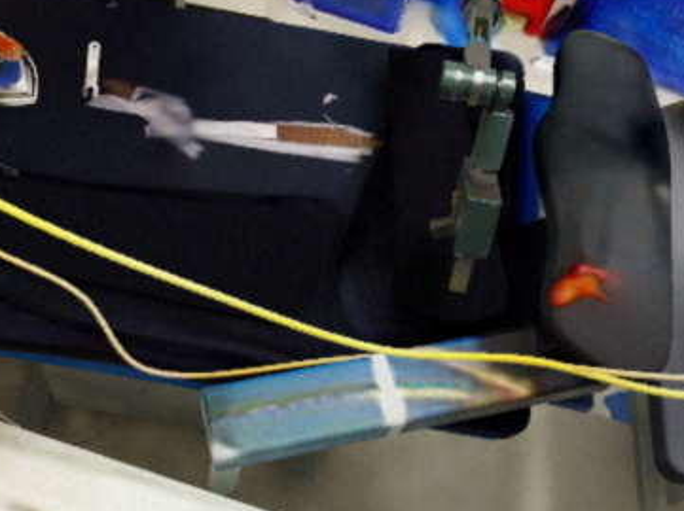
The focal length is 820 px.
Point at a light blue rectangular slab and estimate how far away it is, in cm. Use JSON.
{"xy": [249, 419], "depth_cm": 114.6}
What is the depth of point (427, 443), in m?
2.012
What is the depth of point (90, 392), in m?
1.805
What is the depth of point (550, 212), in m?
1.301
